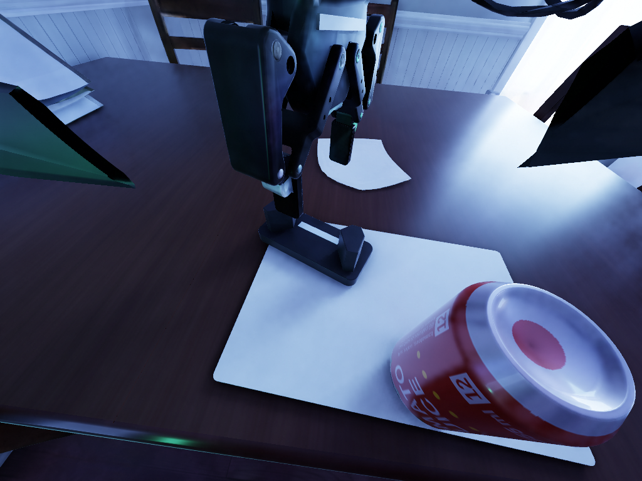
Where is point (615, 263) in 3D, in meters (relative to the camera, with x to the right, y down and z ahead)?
(0.404, 0.031, 0.285)

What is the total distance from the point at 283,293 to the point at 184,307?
10.2 centimetres

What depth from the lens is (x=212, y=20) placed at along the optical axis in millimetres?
74

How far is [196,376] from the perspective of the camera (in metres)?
0.179

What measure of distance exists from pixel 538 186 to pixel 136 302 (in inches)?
25.69

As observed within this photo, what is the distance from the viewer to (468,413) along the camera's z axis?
0.323ft

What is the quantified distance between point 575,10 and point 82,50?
1.278m

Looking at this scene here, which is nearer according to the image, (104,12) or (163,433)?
(163,433)

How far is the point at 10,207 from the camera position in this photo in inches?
11.34

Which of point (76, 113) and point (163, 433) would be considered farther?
point (76, 113)

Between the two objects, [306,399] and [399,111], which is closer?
[306,399]

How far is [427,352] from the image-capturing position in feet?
0.382

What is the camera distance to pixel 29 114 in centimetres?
1.0

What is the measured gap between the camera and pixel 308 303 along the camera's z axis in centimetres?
21.7

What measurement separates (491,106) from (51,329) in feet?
3.507

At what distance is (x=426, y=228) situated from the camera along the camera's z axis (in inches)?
12.10

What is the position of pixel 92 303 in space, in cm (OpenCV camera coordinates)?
(-23.4, 6.4, 21.3)
